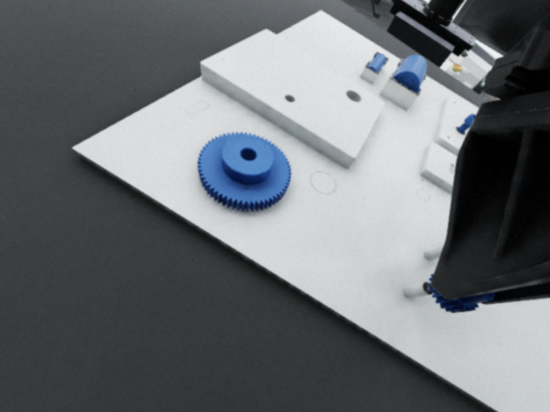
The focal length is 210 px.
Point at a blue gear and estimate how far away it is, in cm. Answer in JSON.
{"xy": [249, 179], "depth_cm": 13.5}
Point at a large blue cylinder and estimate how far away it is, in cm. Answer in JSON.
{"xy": [416, 70], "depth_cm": 23.7}
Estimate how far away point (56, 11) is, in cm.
18.6
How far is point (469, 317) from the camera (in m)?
0.154
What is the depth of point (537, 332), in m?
0.165
